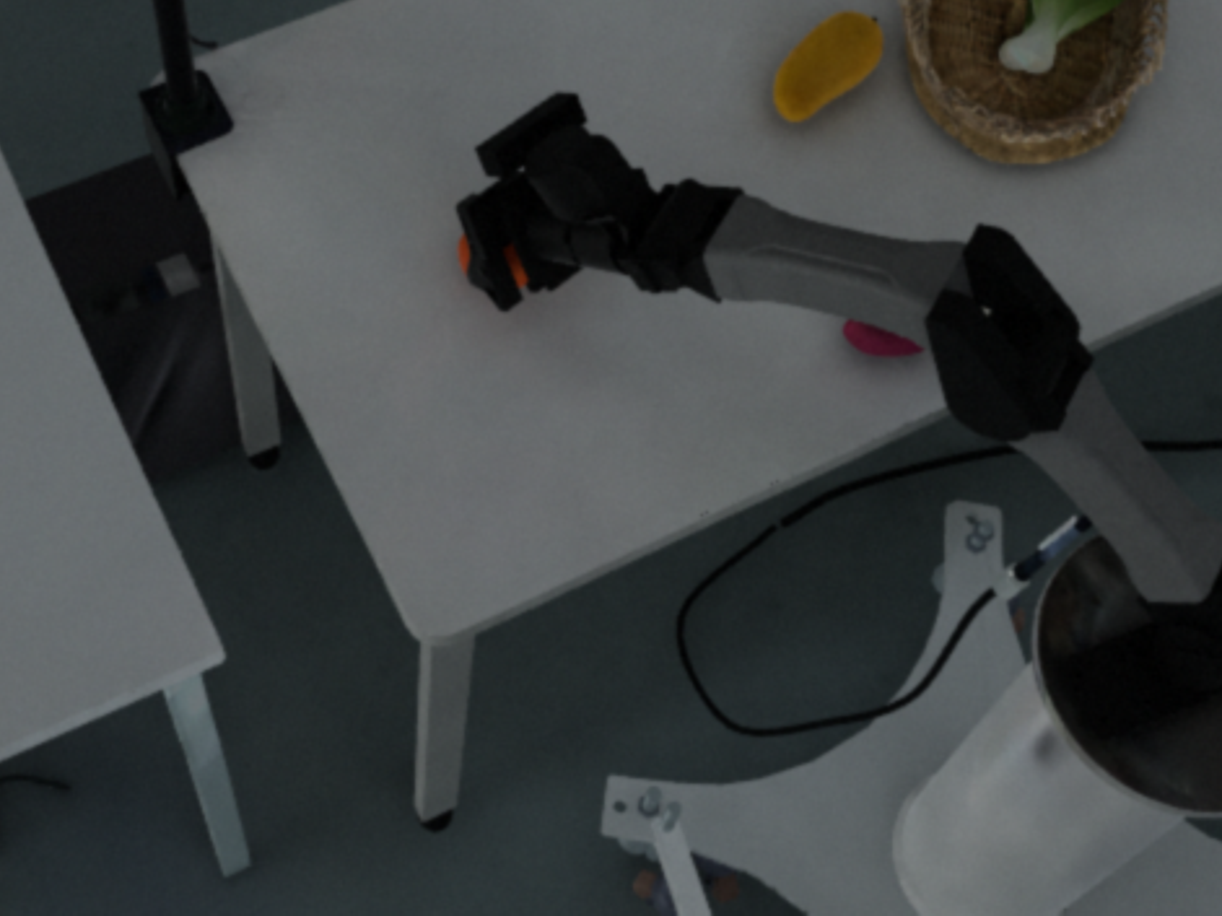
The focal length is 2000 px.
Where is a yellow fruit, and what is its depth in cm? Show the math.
Location: (808, 89)
Opposite edges: (773, 103), (876, 25)
Apparent size = sqrt((876 - 773)^2 + (103 - 25)^2) = 129 px
Actual size: about 11.9 cm
Distance from the camera = focal length * actual size / apparent size = 2000 * 11.9 / 129 = 184.5 cm
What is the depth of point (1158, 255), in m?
1.763
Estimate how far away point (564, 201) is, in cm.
149.5
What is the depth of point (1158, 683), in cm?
156.1
